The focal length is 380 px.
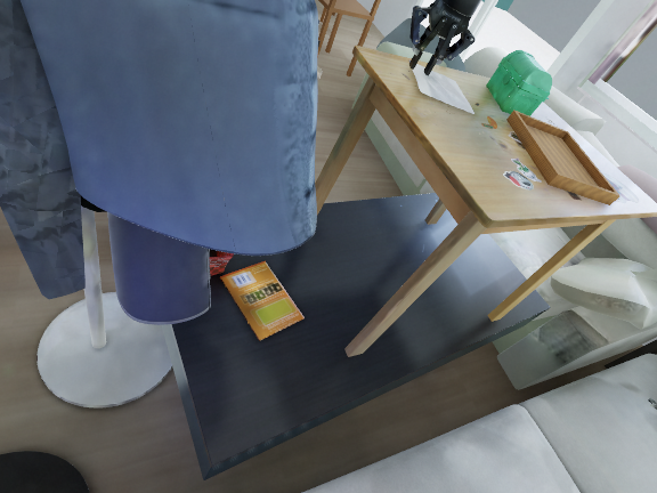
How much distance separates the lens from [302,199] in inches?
18.57

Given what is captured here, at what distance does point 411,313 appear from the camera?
3.593ft

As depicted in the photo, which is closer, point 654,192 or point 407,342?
point 407,342

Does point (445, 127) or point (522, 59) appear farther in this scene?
point (522, 59)

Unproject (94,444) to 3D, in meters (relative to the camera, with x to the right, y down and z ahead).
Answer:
(-0.597, 0.506, 0.988)

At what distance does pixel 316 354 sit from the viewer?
907 millimetres

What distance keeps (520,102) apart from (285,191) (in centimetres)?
69.2

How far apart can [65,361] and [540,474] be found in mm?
1291

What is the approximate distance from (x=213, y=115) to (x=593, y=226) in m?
0.918

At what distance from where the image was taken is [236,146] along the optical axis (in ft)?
1.248

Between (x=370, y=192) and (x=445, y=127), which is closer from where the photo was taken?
(x=445, y=127)

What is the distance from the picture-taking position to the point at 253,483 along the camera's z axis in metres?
1.046

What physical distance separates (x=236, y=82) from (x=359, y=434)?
3.862ft

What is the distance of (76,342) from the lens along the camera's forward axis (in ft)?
3.636

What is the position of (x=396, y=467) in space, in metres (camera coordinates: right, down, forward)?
(0.153, 0.494, 0.841)

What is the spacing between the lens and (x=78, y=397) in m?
1.024

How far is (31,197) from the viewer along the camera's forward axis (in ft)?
1.614

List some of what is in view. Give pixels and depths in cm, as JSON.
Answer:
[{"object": "green toy chest", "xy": [514, 75], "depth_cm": 85.0}, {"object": "orange booklet", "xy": [256, 289], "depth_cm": 96.0}]
